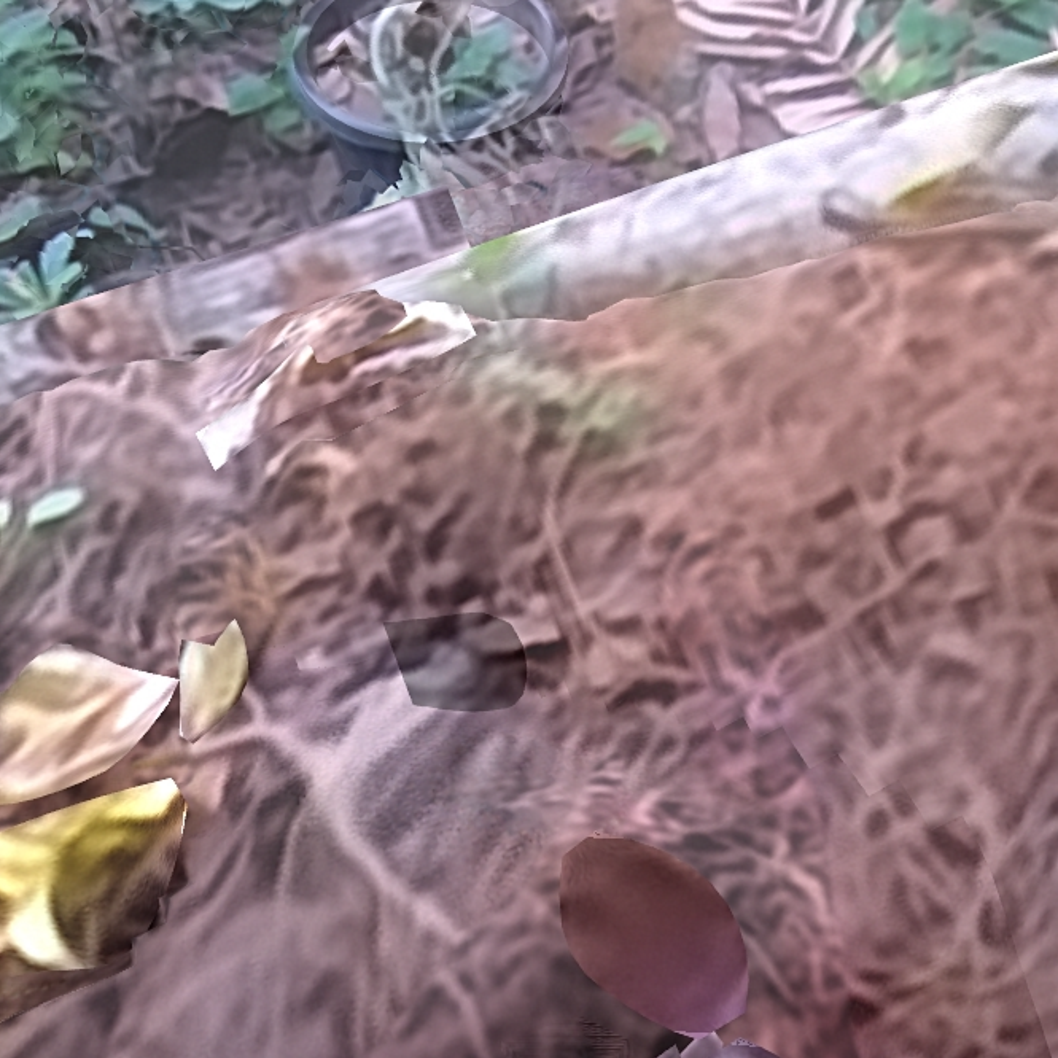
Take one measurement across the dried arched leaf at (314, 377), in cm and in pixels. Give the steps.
Actual size ≈ 6.1 cm
Edge pixels: (199, 437), (455, 305)
Apparent size = √((455 − 199)² + (437 − 305)²) = 288 px
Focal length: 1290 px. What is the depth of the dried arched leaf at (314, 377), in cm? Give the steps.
Distance = focal length × actual size / apparent size = 1290 × 6.1 / 288 = 27.3 cm
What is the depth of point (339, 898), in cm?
17.9
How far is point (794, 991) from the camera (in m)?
0.18
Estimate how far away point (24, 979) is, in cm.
19.6
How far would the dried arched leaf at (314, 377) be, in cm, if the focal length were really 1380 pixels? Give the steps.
Distance = focal length × actual size / apparent size = 1380 × 6.1 / 288 = 29.2 cm
